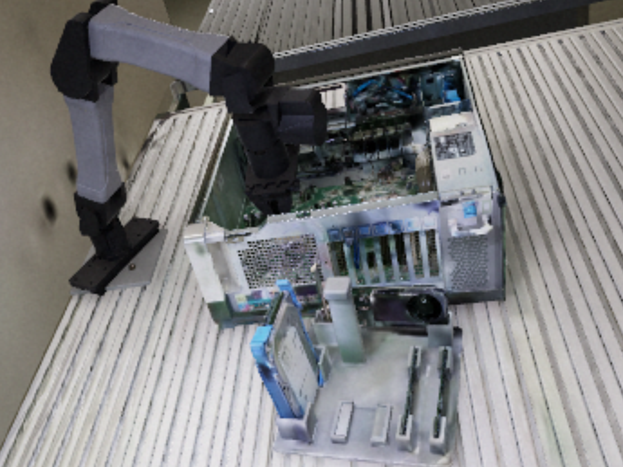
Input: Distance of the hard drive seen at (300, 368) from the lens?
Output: Approx. 81.0cm
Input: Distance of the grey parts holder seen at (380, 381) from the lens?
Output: Approx. 85.9cm
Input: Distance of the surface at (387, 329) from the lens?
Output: Approx. 93.2cm
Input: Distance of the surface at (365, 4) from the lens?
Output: Approx. 201.2cm
